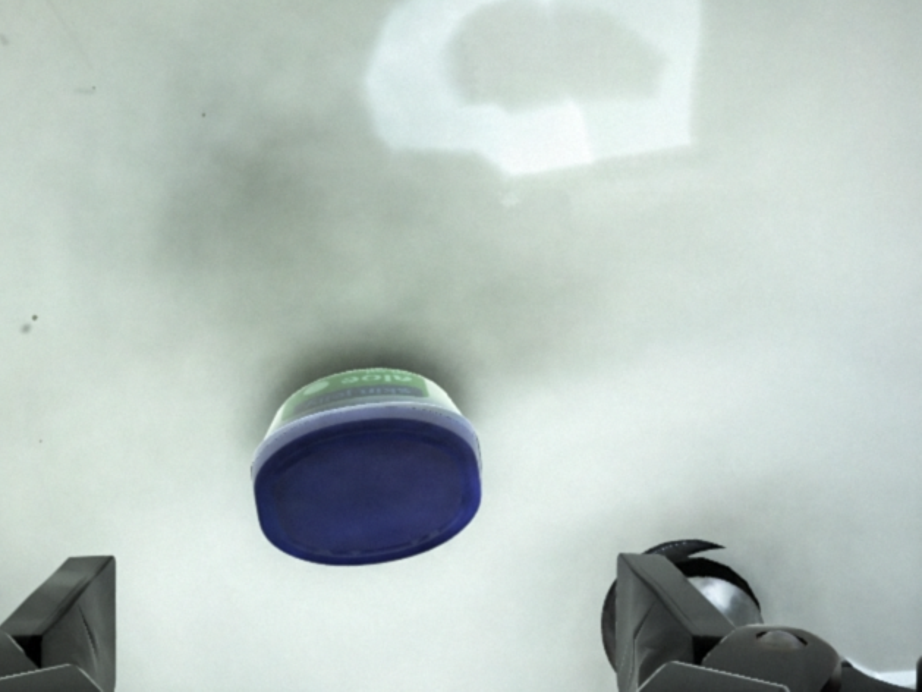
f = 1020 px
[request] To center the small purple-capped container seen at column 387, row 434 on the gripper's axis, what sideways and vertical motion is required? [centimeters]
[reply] 0.5cm to the right and 1.6cm up
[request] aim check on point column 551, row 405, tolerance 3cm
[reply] no
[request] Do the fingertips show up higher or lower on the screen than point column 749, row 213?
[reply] lower
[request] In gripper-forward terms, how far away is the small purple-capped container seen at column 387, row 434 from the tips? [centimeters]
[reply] 6.8cm
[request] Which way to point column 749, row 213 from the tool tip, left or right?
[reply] right
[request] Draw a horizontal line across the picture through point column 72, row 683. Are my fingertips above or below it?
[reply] above
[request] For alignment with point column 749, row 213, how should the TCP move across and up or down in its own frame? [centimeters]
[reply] 10.5cm to the right and 6.9cm up
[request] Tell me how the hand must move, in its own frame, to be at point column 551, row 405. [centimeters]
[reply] 5.4cm to the right, 1.5cm up and 12.6cm forward
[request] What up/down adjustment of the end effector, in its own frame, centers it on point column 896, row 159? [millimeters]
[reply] 83mm up
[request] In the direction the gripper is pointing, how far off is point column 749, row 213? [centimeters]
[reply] 11.1cm
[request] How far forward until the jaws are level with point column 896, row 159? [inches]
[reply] 4.1in
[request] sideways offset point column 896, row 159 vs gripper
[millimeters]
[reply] 142mm to the right
